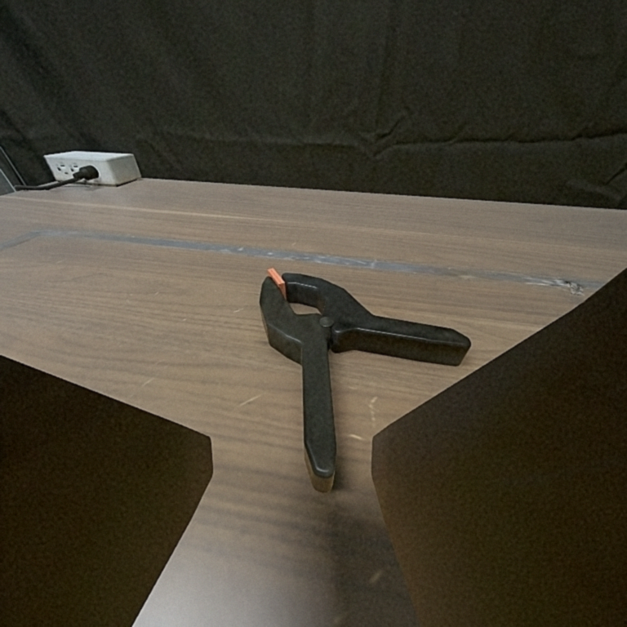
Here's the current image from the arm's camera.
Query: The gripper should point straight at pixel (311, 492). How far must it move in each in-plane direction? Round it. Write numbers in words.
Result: Right: zero inches; down: two inches.
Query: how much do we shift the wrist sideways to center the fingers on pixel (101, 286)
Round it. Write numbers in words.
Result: Left: eight inches.
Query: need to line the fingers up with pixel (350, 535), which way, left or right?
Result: Right.
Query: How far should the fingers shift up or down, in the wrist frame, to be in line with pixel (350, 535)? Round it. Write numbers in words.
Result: Down: two inches.
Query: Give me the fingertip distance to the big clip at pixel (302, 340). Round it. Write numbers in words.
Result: Four inches.
